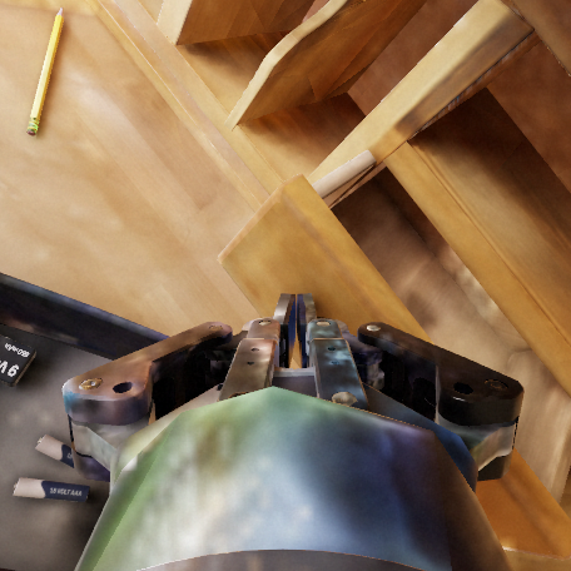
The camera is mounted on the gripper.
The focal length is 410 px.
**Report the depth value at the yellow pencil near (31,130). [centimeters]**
36.5 cm.

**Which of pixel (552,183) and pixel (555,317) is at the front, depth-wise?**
Pixel (555,317).

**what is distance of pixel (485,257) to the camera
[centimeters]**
21.4 cm.

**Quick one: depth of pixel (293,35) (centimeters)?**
22.6 cm.

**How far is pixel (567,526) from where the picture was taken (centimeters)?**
18.4 cm.

